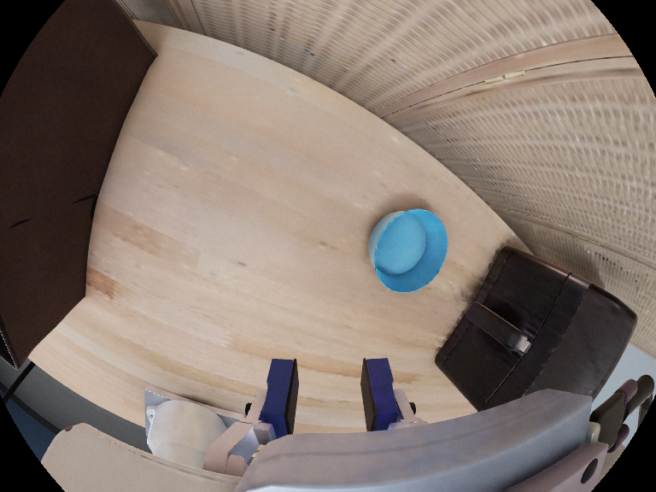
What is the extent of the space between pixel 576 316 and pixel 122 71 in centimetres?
68.0

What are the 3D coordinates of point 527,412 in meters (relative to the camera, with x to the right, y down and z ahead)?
(0.043, 0.036, 0.032)

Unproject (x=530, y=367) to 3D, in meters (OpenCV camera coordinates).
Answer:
(0.319, 0.192, 0.266)

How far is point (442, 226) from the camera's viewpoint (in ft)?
1.042

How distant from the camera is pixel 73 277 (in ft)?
0.707

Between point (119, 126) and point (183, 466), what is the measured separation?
36.0 centimetres

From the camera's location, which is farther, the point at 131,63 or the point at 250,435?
the point at 131,63

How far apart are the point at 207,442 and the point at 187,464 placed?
65mm

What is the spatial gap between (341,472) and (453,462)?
0.017m

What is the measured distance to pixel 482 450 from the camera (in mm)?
25

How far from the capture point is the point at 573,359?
20.7cm

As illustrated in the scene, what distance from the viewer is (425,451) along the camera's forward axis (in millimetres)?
30

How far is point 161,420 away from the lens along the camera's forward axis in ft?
0.959

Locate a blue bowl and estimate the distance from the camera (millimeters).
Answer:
[407,238], 355 millimeters

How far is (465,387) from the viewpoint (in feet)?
1.158

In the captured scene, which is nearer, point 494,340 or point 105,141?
point 105,141

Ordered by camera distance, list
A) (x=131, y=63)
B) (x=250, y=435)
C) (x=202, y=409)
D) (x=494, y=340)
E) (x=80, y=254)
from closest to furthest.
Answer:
(x=250, y=435)
(x=131, y=63)
(x=80, y=254)
(x=202, y=409)
(x=494, y=340)

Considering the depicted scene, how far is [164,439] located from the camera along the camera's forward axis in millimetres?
261
